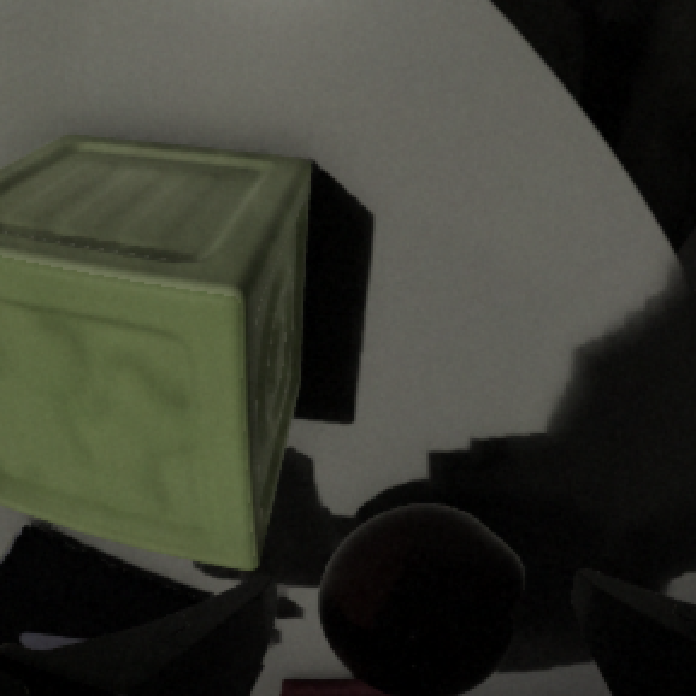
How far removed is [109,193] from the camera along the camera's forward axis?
8.2 centimetres

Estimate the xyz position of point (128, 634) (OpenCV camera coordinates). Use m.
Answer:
(-0.041, 0.056, 0.098)

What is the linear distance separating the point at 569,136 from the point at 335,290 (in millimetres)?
56

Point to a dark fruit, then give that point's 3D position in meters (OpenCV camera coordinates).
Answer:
(386, 603), at (0.007, 0.056, 0.119)

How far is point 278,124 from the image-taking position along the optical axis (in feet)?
0.332

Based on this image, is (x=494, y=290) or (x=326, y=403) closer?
(x=494, y=290)

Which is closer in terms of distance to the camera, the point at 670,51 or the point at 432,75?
the point at 432,75

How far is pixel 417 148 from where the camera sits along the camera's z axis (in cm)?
10.2

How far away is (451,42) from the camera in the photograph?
3.54 inches

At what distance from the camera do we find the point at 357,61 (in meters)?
0.093

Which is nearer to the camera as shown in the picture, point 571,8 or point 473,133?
point 473,133

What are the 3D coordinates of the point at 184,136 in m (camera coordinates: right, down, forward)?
(-0.032, -0.039, 0.104)

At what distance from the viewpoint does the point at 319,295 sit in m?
0.121

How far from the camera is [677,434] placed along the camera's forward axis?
14.0 centimetres

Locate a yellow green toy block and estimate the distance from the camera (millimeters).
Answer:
(99, 367), 71 millimeters

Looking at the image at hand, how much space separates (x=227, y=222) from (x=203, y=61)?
4.0cm

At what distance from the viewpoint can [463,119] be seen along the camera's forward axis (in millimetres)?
98

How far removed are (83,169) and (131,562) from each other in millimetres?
151

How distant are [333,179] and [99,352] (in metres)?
0.057
